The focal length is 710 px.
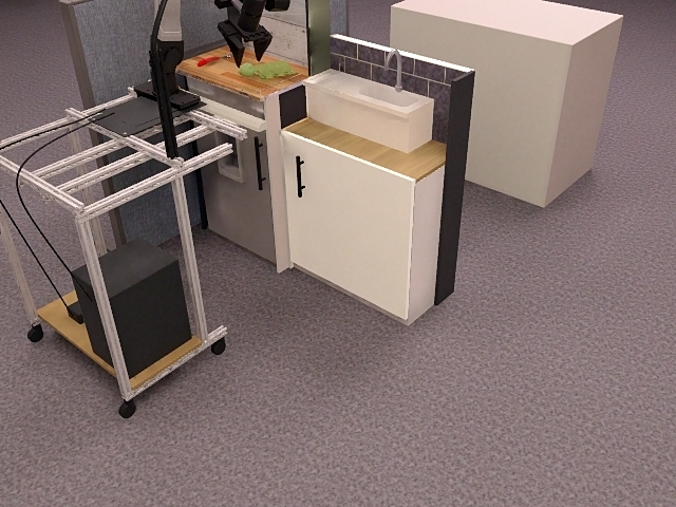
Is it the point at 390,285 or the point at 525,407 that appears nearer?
the point at 525,407

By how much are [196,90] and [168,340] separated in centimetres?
77.8

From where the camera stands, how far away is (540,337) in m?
1.995

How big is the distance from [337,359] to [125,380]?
22.03 inches

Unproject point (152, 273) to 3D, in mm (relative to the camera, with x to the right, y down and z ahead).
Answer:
(-442, 47, 1687)

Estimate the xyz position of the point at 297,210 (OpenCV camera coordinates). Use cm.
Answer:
(-12.2, -12.9, 212.7)

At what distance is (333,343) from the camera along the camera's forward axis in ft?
6.521

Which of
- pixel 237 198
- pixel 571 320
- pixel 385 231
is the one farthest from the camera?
pixel 237 198

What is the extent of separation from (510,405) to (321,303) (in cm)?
64.1

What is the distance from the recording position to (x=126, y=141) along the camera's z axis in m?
1.704

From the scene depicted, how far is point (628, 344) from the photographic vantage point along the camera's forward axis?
6.443ft

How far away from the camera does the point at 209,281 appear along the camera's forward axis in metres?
2.237

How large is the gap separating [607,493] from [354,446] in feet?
1.893

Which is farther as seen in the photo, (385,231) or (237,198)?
(237,198)

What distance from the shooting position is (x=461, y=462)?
5.398ft

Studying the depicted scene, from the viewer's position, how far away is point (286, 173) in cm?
208.2

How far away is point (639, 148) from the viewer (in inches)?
116.04
